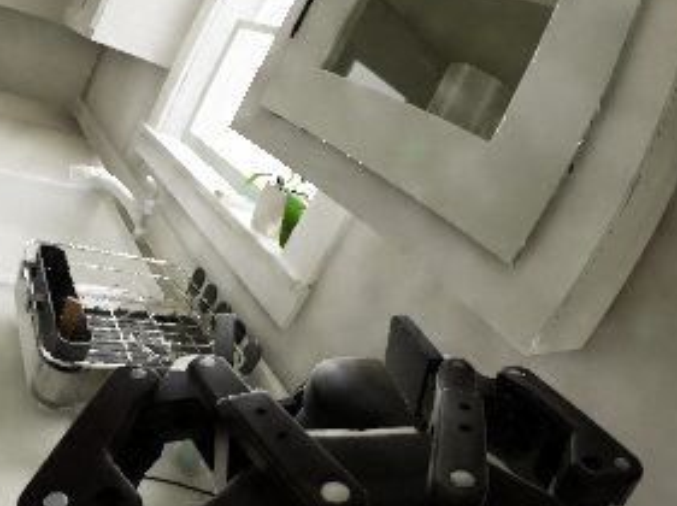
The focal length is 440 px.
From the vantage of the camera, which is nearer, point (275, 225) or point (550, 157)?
point (550, 157)

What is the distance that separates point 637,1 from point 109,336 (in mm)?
872

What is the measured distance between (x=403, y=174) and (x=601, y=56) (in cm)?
16.3

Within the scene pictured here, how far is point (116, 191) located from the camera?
1.021 metres

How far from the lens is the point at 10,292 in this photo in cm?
65.5

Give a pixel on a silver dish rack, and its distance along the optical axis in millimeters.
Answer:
[63,393], 481 millimeters

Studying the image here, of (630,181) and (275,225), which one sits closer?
(630,181)

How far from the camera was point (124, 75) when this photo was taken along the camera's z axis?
1.663m

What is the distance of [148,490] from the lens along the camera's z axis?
1.649ft

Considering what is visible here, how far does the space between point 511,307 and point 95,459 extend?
0.239 m

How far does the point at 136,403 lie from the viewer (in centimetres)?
9.1

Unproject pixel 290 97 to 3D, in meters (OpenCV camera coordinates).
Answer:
(-0.041, -0.149, 0.403)

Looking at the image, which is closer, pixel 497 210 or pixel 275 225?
pixel 497 210

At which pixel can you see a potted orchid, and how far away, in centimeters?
(275, 198), 85.3 centimeters

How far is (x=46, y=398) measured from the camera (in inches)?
18.59

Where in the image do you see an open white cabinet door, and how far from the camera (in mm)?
[408,20], 329 mm

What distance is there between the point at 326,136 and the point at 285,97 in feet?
0.256

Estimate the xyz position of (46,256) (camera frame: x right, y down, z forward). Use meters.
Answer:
(-0.488, 0.002, 0.621)

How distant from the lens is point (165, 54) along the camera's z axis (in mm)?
1287

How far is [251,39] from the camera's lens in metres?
1.324
